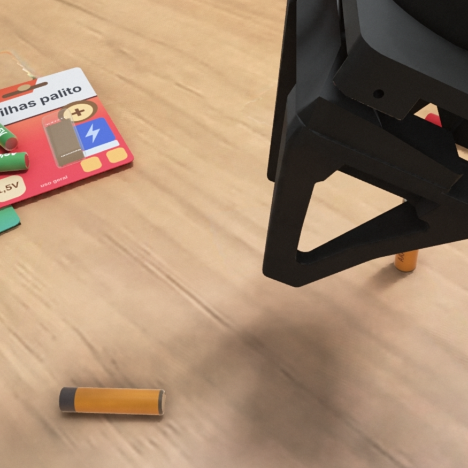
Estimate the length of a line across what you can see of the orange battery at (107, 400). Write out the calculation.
Real size ≈ 4.5 cm
Edges: (59, 399), (165, 402)
Size in the image = √((165 - 59)² + (402 - 399)²) = 106 px
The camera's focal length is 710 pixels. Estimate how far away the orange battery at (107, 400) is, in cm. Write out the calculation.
Depth = focal length × real size / size in the image = 710 × 4.5 / 106 = 30.1 cm
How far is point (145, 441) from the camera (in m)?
0.289
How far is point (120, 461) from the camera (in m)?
0.284
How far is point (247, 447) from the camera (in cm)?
28.2
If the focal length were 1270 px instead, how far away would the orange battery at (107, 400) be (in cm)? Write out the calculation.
Depth = focal length × real size / size in the image = 1270 × 4.5 / 106 = 53.9 cm
